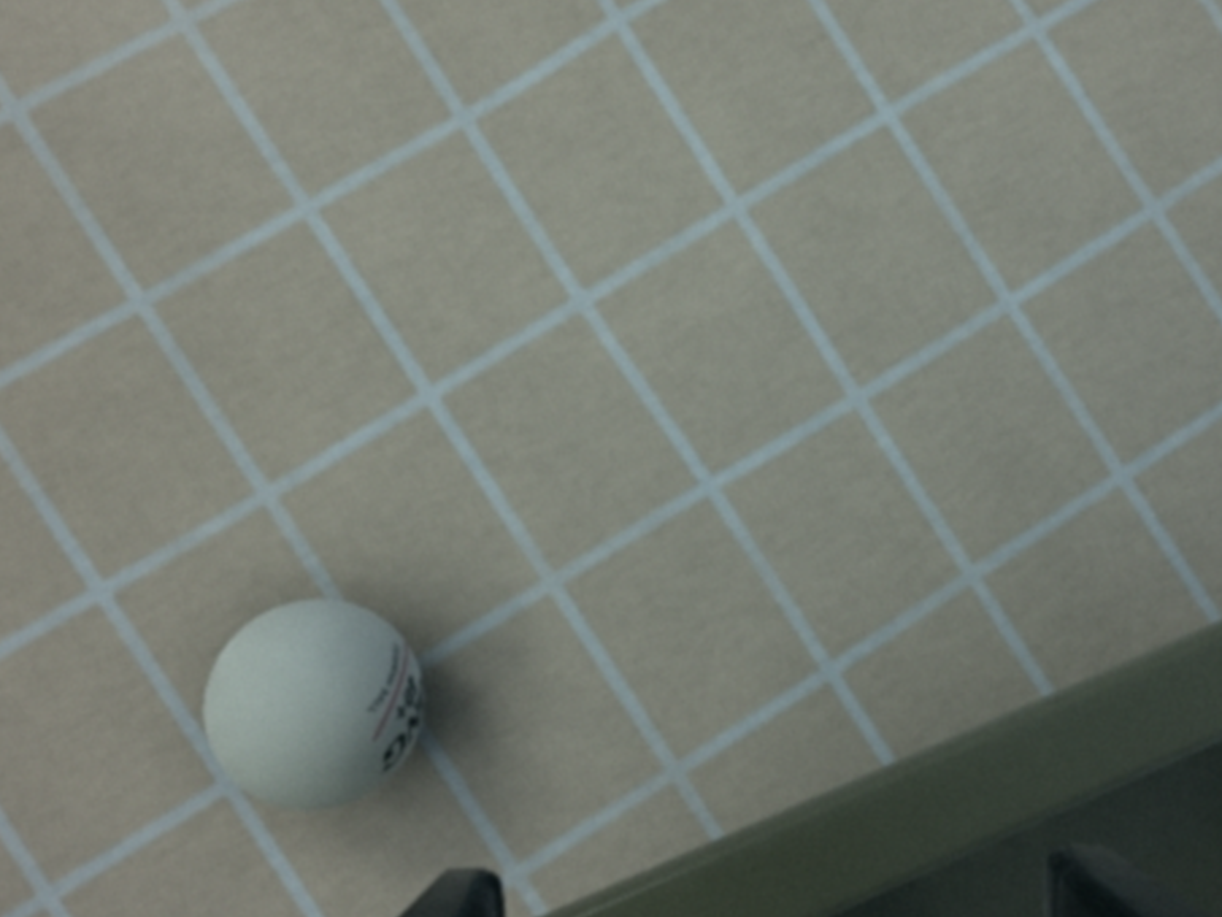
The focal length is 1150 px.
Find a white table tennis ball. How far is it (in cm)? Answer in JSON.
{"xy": [323, 731], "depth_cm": 20.4}
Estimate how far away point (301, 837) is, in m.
0.240
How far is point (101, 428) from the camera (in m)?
0.240
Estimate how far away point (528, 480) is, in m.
0.249
